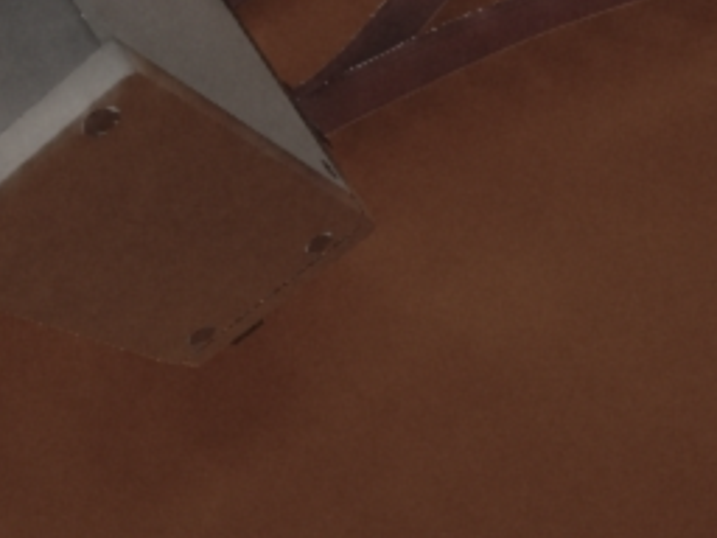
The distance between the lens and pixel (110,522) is thirteen inches.
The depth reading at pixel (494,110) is fifteen inches.
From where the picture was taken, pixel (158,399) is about fourteen inches away.
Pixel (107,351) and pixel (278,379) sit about two inches from each other.
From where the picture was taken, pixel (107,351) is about fourteen inches away.
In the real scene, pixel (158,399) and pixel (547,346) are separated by four inches, point to point.
